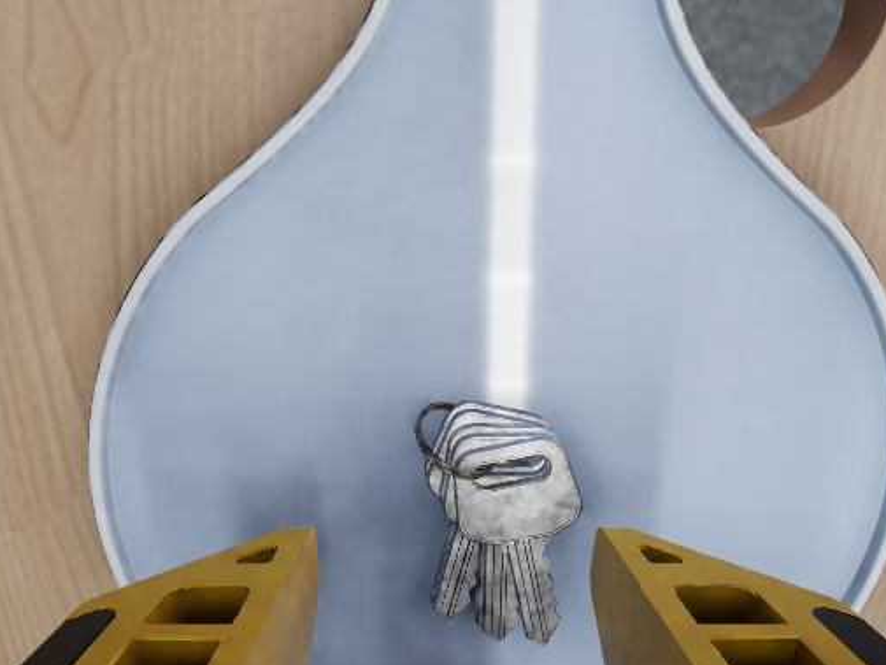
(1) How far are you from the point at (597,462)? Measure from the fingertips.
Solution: Around 43 mm
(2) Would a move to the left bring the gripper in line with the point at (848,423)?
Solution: No
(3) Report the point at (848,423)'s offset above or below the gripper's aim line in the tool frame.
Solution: 3 mm up
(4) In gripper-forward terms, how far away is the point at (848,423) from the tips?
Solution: Around 31 mm
